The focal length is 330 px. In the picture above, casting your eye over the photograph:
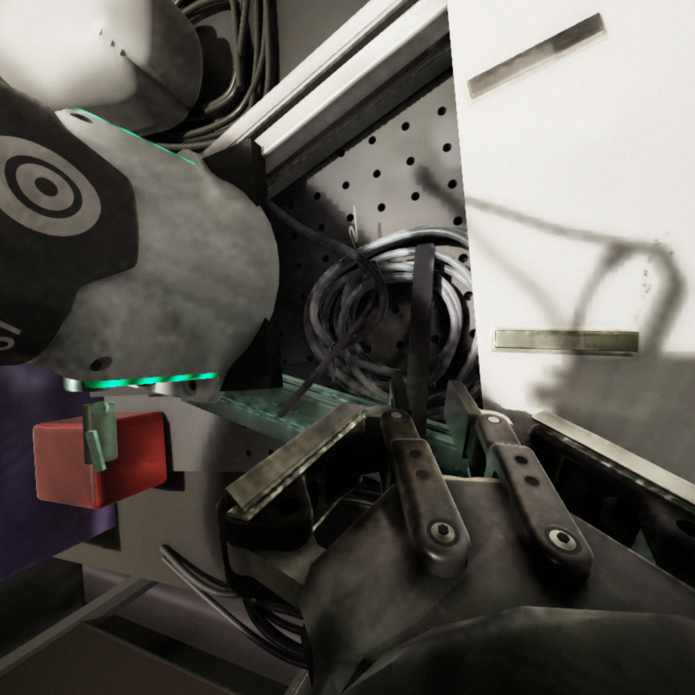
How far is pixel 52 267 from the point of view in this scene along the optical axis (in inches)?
4.88

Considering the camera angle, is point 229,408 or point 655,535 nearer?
point 655,535

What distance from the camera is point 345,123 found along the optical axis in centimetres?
23.2

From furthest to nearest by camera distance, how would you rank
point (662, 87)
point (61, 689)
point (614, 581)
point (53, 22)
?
point (61, 689), point (53, 22), point (662, 87), point (614, 581)

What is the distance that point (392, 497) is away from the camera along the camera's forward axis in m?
0.087

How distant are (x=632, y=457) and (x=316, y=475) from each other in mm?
96

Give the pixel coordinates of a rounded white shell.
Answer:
(46,6)

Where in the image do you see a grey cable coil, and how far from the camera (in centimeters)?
(337,360), 23.9 centimeters

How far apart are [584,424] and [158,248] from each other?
0.712 ft

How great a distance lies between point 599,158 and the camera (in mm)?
146

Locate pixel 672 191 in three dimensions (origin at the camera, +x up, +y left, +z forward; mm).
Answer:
(66, -139, 135)

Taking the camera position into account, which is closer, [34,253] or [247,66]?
[34,253]

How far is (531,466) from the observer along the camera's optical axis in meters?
0.090

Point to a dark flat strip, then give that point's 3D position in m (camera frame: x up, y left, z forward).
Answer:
[422,268], at (0.048, -0.047, 0.200)

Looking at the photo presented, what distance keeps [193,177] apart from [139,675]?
1.482 metres

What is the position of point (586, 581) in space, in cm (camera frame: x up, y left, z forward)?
(-4.9, -5.0, 6.5)

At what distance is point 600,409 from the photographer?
14.4 cm

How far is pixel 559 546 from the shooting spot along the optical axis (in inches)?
2.57

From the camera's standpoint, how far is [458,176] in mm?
216

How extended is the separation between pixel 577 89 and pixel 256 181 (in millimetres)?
185
